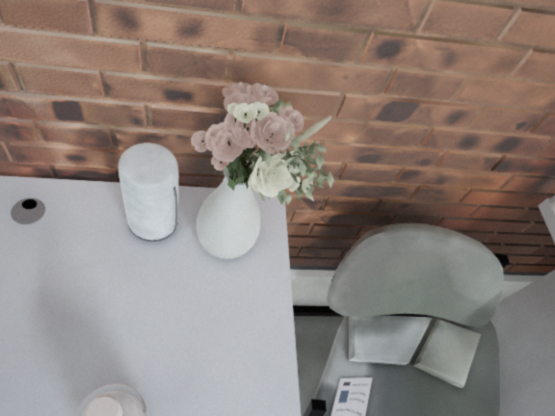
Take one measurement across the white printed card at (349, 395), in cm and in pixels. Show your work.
Actual span ≈ 7.5 cm
Edge pixels: (335, 393), (367, 399)
Span in the image = √((367 − 335)² + (399 − 393)²) = 33 px
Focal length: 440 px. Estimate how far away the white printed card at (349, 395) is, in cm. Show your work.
Depth = focal length × actual span / span in the image = 440 × 7.5 / 33 = 100.0 cm
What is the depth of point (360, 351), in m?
1.021
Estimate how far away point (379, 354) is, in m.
1.024
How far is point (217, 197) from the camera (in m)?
0.708
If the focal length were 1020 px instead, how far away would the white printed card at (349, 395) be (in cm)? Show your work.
Depth = focal length × actual span / span in the image = 1020 × 7.5 / 33 = 231.8 cm
